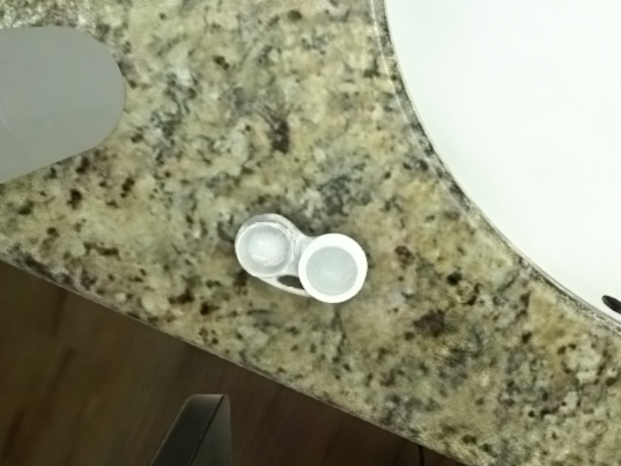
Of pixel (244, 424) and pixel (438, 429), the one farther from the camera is pixel (244, 424).
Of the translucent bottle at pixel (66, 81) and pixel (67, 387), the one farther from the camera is pixel (67, 387).
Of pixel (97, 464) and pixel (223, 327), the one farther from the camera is pixel (97, 464).
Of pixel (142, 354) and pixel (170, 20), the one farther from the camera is pixel (142, 354).
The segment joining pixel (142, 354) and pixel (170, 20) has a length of 1053 millimetres.
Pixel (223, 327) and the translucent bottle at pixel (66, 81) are 146 millimetres apart.
